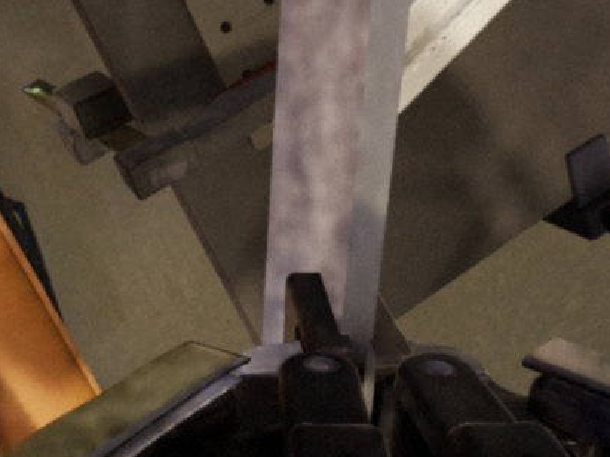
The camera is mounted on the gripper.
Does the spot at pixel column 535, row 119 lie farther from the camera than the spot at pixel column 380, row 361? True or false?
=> True.
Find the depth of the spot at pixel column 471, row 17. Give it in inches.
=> 17.0 inches.
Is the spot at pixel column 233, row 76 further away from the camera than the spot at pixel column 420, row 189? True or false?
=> False.
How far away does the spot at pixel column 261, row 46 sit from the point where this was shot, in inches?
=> 16.8 inches.
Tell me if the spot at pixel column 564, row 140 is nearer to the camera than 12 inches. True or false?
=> False.
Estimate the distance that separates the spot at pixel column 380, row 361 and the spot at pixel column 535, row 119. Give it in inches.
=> 16.6 inches.
